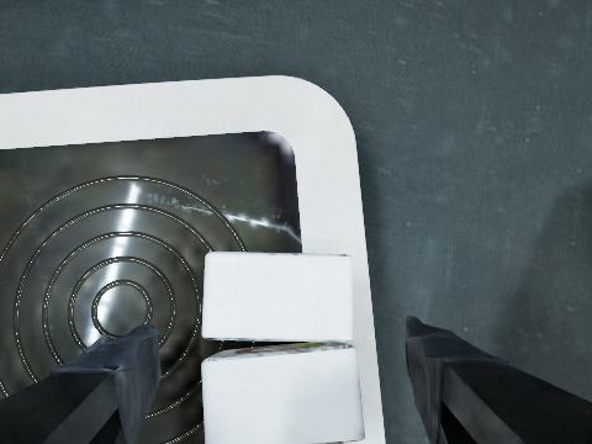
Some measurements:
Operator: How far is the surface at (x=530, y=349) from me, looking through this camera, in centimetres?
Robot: Maybe 20.1 cm.
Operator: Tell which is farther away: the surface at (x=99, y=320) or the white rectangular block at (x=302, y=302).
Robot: The surface at (x=99, y=320) is the more distant one.
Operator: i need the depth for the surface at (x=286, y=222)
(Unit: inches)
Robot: I'd estimate 6.7 in.
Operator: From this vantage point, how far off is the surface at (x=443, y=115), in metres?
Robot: Maybe 0.215 m.
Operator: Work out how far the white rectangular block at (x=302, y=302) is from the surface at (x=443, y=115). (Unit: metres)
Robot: 0.119 m
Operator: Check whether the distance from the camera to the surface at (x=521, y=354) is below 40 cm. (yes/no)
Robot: yes
